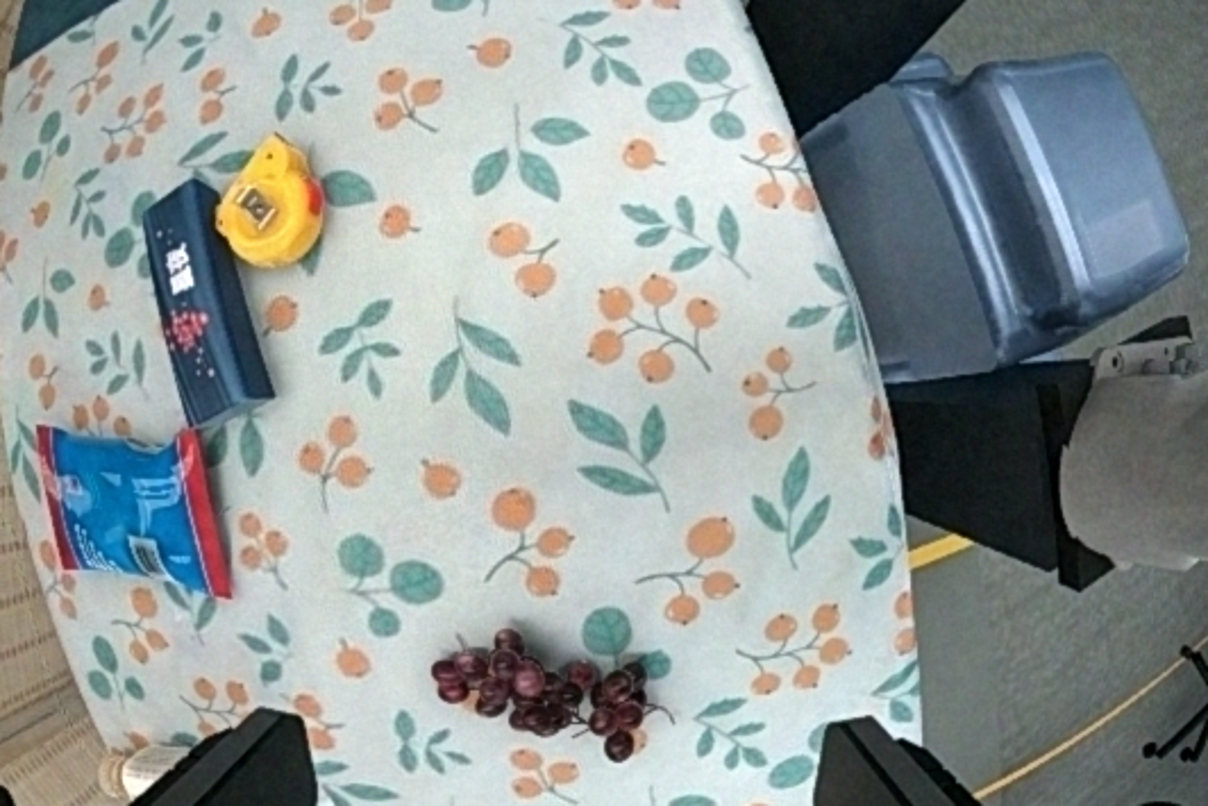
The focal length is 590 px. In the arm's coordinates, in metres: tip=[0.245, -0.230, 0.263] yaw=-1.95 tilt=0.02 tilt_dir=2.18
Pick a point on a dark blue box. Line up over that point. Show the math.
Dark blue box: pixel (200, 341)
Where the gripper would land: (584, 487)
Offset right in the picture ≈ -0.240 m
Offset up in the picture ≈ 0.086 m
Picture right, in the arm's axes = (cos(yaw), sin(yaw)) = (cos(-1.95), sin(-1.95)) = (-0.370, -0.929)
Picture up, in the arm's axes = (-sin(yaw), cos(yaw)) = (0.929, -0.370)
Move = offset right × picture right + offset up × picture up = -0.240 × (-0.370, -0.929) + 0.086 × (0.929, -0.370) = (0.169, 0.191) m
Target = tip + move = (0.245, -0.230) + (0.169, 0.191) = (0.414, -0.039) m
Length of the move = √(0.169² + 0.191²) = 0.255 m
Lined up before the move (within 0.02 m)? 0.255 ≥ 0.02, so no
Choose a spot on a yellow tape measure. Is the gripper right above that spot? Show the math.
Yellow tape measure: pixel (278, 223)
Where the gripper would land: (584, 487)
Offset right in the picture ≈ -0.192 m
Offset up in the picture ≈ 0.160 m
Picture right, in the arm's axes = (cos(yaw), sin(yaw)) = (cos(-1.95), sin(-1.95)) = (-0.370, -0.929)
Picture up, in the arm's axes = (-sin(yaw), cos(yaw)) = (0.929, -0.370)
Move = offset right × picture right + offset up × picture up = -0.192 × (-0.370, -0.929) + 0.160 × (0.929, -0.370) = (0.220, 0.119) m
Target = tip + move = (0.245, -0.230) + (0.220, 0.119) = (0.465, -0.111) m
Length of the move = √(0.220² + 0.119²) = 0.250 m
Lined up (within 0.02 m)? 0.250 ≥ 0.02, so no
